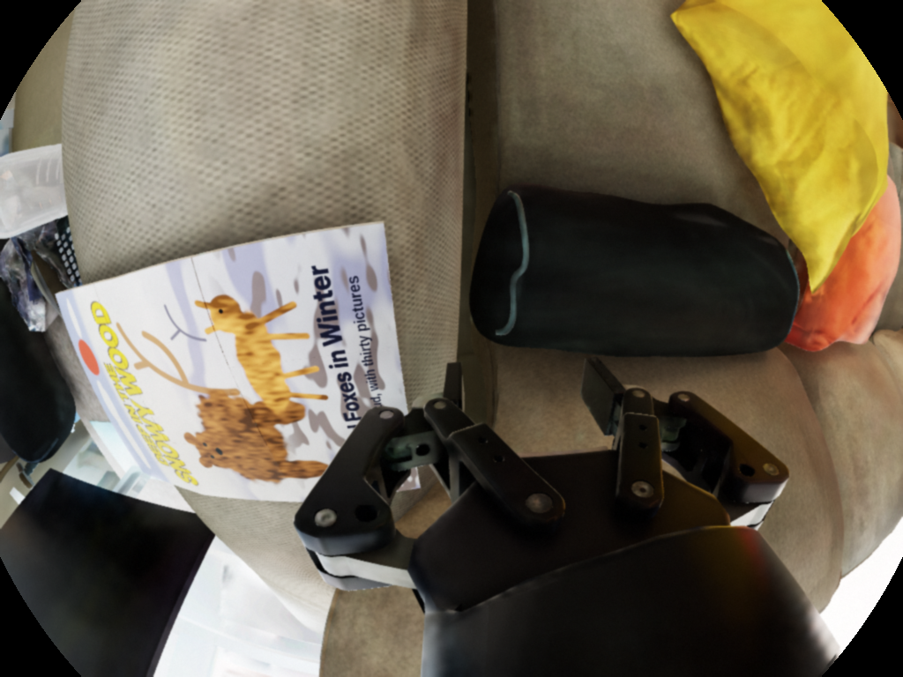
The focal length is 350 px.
side shift to align with the black bolster pillow located at <609, 262> = 89 mm to the right
side shift to align with the yellow pillow located at <794, 168> = 381 mm to the right
Fingers up or down in cam image for the spot at <422, 44> = up
tool-frame up/down offset to the yellow pillow located at <794, 168> = 188 mm up
Cam view up-or-down from the gripper axis for the spot at <210, 531> = down
the black bolster pillow located at <609, 262> along-axis distance ahead of gripper = 107 mm
